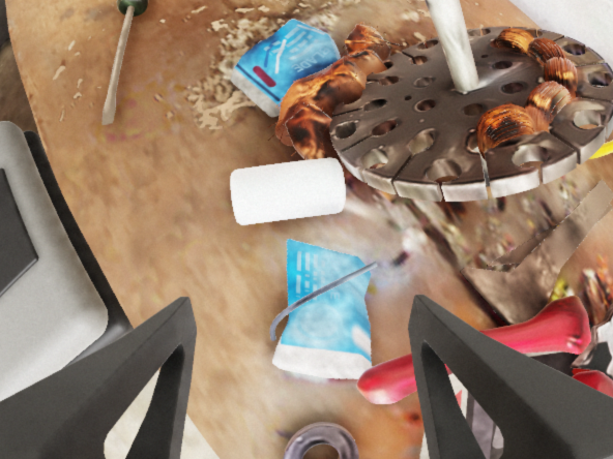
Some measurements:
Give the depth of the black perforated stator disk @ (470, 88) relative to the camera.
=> 161 mm
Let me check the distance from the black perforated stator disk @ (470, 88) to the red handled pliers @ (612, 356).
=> 165 mm
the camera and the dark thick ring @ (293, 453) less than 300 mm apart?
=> Yep
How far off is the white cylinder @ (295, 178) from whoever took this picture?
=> 177 mm
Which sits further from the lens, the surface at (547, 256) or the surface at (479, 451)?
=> The surface at (547, 256)
